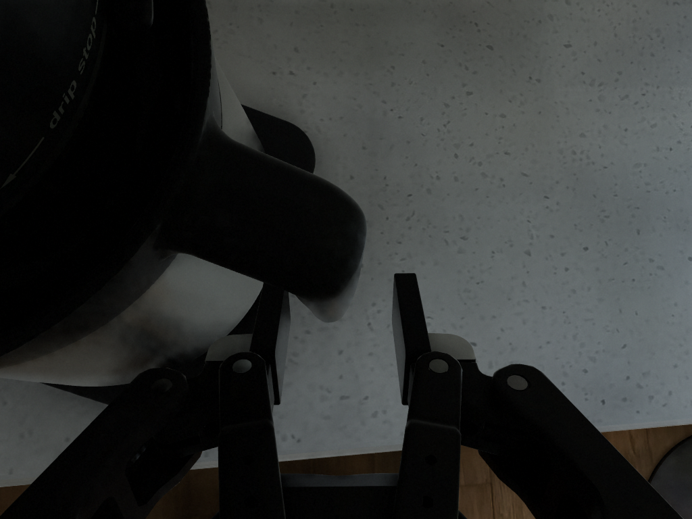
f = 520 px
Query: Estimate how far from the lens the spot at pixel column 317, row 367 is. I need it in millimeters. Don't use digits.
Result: Three hundred fifteen millimetres
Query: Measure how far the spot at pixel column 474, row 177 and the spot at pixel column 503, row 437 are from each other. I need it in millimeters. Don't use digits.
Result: Two hundred forty-one millimetres
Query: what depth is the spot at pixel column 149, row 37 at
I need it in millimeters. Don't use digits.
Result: One hundred thirty-two millimetres
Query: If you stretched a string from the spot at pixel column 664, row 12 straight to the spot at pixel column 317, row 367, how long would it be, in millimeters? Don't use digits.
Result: Three hundred fifty-five millimetres
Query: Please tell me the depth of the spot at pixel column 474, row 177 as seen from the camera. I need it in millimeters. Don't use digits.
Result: Three hundred forty-four millimetres
